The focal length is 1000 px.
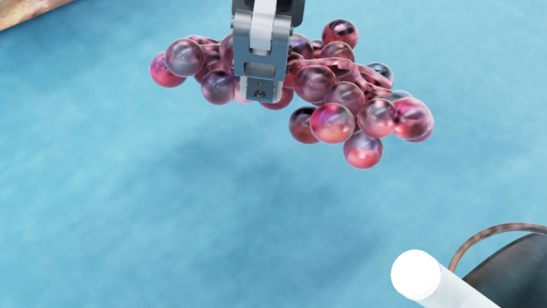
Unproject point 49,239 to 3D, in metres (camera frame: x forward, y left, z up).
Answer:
(0.577, 0.129, -0.049)

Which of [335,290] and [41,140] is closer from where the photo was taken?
[335,290]

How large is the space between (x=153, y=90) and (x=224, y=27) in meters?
0.073

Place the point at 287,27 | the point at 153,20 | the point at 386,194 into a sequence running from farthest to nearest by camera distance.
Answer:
the point at 153,20
the point at 386,194
the point at 287,27

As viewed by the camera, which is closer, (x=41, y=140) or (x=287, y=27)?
(x=287, y=27)

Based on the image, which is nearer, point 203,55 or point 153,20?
point 203,55

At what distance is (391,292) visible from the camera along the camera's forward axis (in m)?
0.573

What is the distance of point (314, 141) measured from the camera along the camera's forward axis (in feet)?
1.716

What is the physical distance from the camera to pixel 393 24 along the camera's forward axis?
697 millimetres

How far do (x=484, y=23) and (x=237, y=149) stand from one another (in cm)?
20.9

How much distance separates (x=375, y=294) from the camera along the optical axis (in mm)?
571

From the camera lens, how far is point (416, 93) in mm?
662

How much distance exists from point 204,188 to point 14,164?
11.5 centimetres

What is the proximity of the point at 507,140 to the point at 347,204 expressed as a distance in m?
0.120

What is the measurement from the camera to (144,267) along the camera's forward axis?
0.571 metres

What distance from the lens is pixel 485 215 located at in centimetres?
60.9

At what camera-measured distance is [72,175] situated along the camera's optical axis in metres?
0.604

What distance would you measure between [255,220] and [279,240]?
1.9 cm

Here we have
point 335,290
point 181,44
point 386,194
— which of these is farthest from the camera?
point 386,194

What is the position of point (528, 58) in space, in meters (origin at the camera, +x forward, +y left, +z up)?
(0.688, -0.175, 0.066)

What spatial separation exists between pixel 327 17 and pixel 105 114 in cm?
17.2

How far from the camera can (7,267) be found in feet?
1.852

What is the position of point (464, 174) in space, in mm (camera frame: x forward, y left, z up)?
(626, -120, -13)
